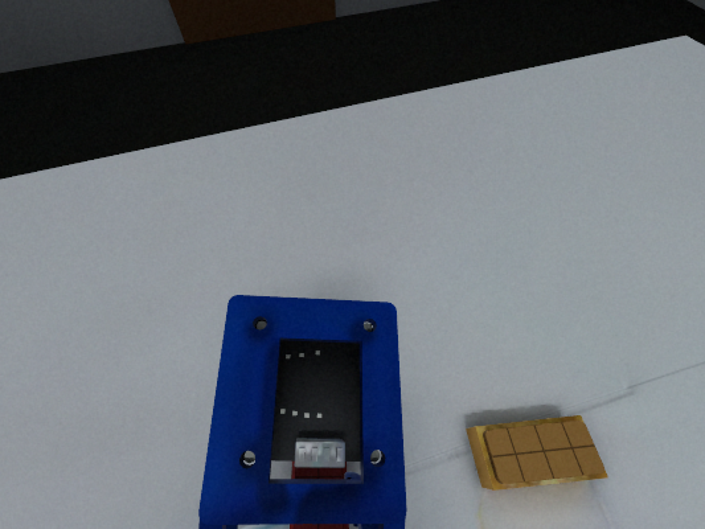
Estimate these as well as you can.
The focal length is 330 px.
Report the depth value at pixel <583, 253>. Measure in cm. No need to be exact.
About 29 cm from the camera.
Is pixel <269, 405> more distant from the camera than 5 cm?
Yep.
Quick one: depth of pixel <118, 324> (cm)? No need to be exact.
Close to 25 cm.
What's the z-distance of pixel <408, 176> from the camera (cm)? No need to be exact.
33 cm.
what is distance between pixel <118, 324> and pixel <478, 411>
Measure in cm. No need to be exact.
That's roughly 27 cm.
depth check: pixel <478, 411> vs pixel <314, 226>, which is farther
Pixel <314, 226> is further.
